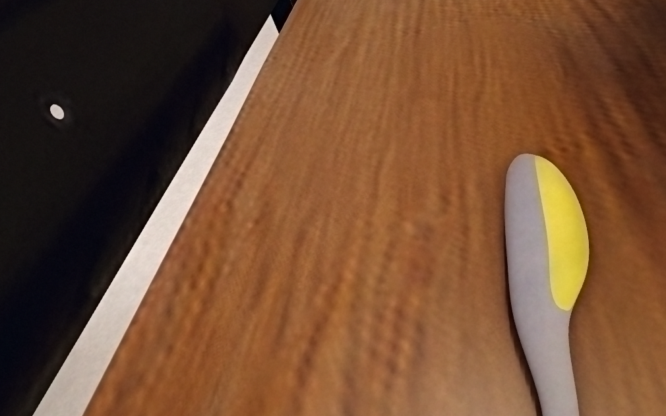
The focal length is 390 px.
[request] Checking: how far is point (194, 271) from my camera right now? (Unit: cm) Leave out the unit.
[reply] 14.7
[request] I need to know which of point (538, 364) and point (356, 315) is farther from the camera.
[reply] point (356, 315)
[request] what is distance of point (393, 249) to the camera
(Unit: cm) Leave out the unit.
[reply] 12.4
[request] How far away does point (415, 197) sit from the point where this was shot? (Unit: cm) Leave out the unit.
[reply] 13.6
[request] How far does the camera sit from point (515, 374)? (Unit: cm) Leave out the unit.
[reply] 8.7
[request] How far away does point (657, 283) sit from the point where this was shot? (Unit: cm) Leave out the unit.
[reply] 8.9
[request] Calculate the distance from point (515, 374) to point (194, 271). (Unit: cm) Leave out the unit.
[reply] 11.2
